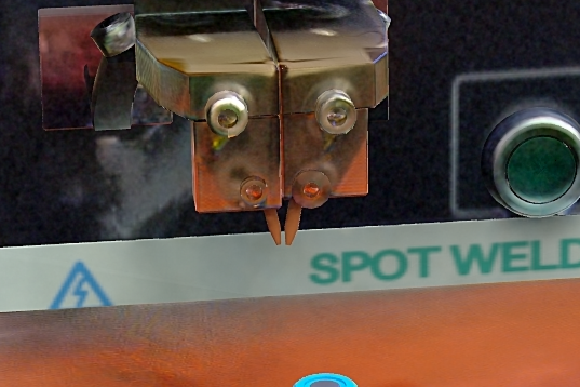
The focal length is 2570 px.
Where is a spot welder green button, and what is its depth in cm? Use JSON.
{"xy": [530, 175], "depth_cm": 76.3}
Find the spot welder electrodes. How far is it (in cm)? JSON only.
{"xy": [295, 85], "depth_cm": 59.5}
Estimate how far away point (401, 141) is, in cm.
76.3
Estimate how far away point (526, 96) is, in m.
0.765
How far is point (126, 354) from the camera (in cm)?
69.0
